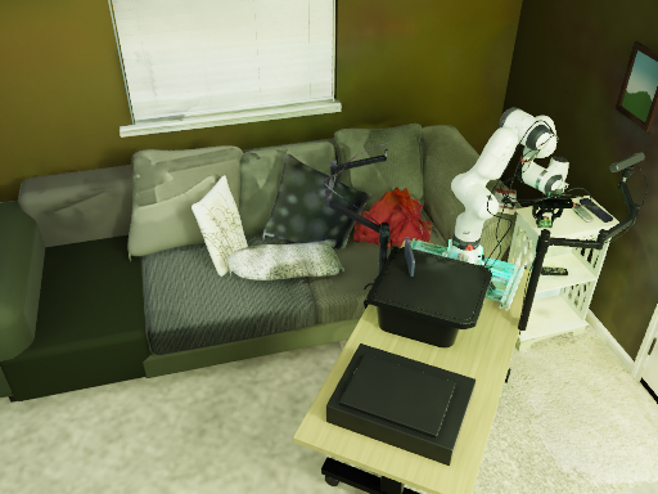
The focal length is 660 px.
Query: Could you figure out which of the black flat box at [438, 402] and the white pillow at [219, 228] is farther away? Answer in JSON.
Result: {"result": "white pillow"}
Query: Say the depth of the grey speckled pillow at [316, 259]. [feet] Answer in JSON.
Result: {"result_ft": 11.1}
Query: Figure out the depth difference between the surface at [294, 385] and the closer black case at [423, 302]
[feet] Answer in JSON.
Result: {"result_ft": 2.9}
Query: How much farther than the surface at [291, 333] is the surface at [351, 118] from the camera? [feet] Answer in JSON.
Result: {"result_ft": 2.1}
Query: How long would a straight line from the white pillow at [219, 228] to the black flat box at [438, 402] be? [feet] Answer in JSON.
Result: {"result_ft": 5.3}
